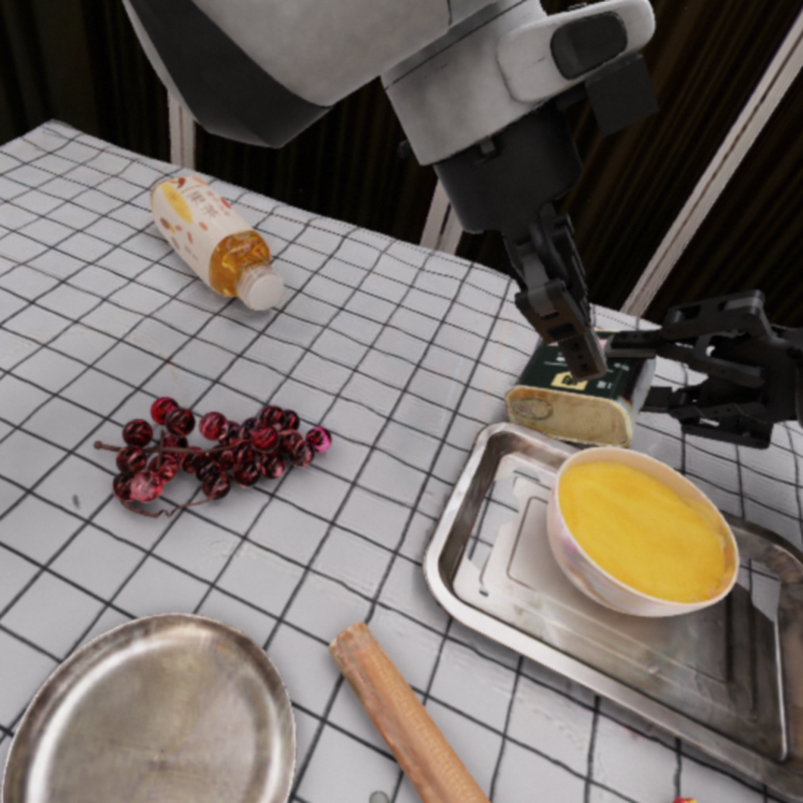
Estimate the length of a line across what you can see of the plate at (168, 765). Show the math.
Real size ≈ 13.9 cm
Edge pixels: (12, 741), (297, 741)
Size in the image = 297 − 12 = 285 px
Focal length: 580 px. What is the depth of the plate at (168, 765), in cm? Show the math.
Depth = focal length × real size / size in the image = 580 × 13.9 / 285 = 28.3 cm
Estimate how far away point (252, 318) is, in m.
0.542
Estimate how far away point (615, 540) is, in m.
0.369
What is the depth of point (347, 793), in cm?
29.5
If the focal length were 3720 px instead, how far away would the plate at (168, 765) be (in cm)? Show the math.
Depth = focal length × real size / size in the image = 3720 × 13.9 / 285 = 181.4 cm
